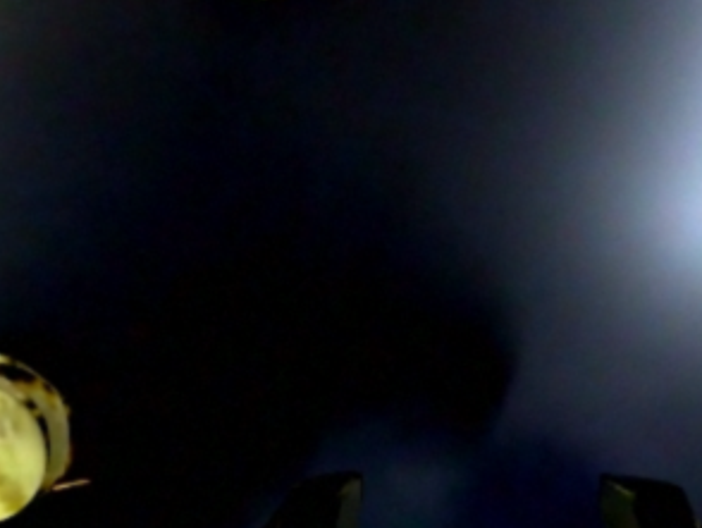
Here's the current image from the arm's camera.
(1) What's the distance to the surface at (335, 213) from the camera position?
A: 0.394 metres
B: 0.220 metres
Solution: B
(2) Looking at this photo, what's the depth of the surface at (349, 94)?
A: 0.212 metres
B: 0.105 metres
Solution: A
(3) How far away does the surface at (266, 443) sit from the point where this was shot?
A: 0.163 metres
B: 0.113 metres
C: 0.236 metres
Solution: C
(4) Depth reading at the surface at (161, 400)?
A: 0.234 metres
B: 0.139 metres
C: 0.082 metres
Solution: A
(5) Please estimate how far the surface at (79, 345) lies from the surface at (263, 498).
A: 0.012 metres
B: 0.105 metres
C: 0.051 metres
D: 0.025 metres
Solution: C
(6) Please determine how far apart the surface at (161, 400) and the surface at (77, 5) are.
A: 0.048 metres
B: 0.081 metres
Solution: B
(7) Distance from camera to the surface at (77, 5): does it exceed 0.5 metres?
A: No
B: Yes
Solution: A
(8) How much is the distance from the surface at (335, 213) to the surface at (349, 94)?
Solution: 0.024 metres.
